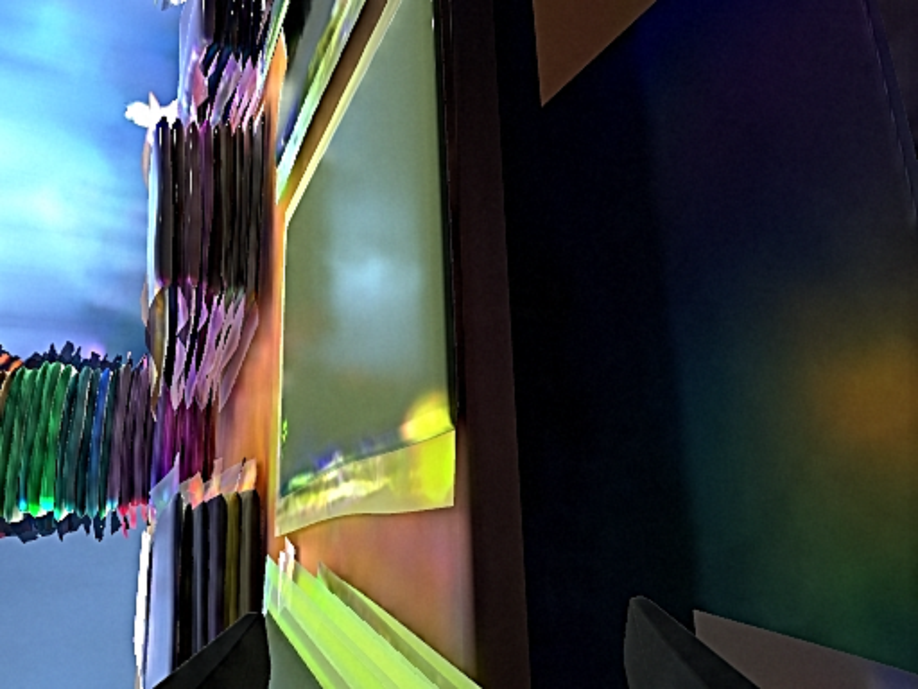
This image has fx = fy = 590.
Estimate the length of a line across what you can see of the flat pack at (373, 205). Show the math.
True size: about 31.8 cm
Edges: (364, 512), (380, 16)
Size in the image = sqrt((380 - 364)^2 + (512 - 16)^2) = 496 px
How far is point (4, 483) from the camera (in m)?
0.858
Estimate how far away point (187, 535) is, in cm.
61.7
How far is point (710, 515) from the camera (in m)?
0.459
